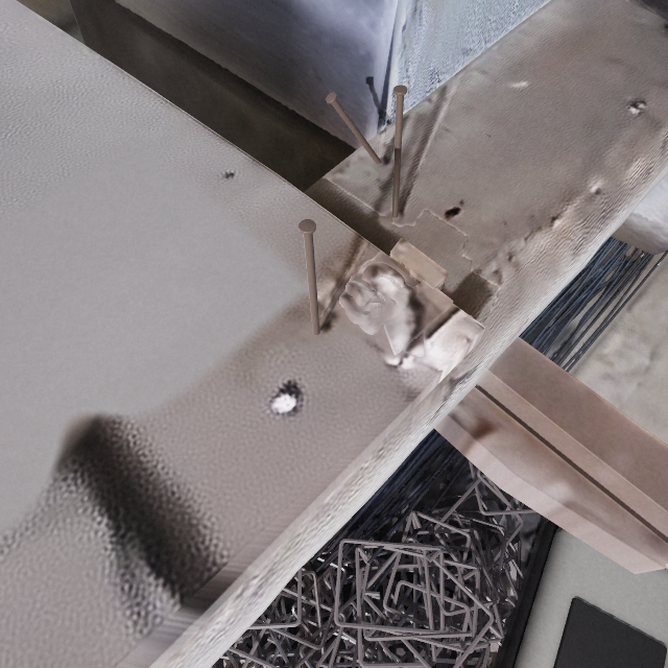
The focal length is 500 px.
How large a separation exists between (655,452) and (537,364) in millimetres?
66

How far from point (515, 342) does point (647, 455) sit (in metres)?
0.080

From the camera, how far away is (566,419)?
24.6 cm

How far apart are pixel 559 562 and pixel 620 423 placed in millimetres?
763

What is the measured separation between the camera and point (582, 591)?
83.5 centimetres

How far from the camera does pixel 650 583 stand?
0.839 meters

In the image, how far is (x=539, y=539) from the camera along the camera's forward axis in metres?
0.983

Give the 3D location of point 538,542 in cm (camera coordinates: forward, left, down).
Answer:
(98.1, -40.0, 40.8)

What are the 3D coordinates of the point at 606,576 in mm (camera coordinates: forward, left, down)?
(845, -461, 410)

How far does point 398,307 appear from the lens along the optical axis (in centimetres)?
17.1

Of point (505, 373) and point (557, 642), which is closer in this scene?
point (505, 373)

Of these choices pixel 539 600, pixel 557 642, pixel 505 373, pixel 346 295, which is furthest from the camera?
pixel 539 600

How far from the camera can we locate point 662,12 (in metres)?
0.267

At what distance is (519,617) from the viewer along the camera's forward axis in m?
0.902

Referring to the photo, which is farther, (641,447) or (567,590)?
(567,590)

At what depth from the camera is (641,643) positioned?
2.596ft

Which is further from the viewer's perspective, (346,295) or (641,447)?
(641,447)

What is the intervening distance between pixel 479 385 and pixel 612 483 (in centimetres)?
7.8

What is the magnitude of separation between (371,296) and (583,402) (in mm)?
145

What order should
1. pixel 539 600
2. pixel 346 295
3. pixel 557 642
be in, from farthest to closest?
pixel 539 600, pixel 557 642, pixel 346 295

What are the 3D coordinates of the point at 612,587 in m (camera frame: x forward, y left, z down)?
(0.837, -0.466, 0.424)

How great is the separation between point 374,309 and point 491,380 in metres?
0.123

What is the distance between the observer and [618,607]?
82.2 centimetres
